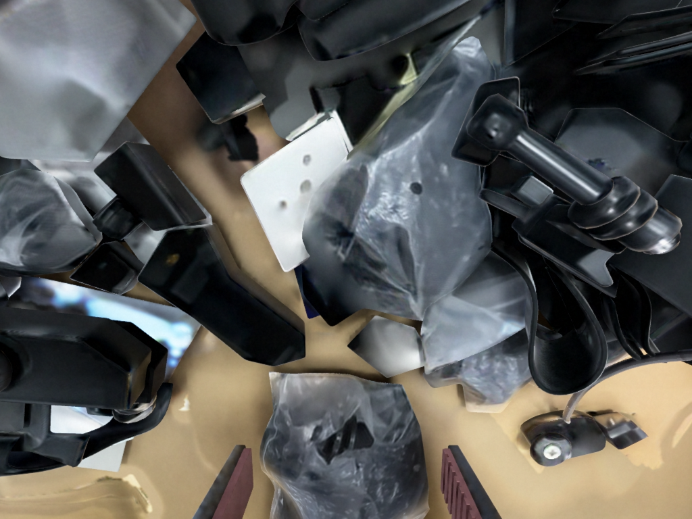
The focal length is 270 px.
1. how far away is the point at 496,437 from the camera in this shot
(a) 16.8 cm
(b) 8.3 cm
a
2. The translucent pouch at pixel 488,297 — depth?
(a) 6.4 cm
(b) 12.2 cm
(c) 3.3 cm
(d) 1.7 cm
b
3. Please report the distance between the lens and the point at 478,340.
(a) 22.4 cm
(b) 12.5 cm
b
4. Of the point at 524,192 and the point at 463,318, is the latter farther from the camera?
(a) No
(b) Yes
b
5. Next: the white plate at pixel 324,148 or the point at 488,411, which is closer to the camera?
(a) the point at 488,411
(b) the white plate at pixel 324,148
b
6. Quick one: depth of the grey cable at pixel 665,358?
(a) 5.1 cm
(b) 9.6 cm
b
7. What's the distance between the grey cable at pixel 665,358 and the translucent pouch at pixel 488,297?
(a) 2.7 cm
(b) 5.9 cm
b
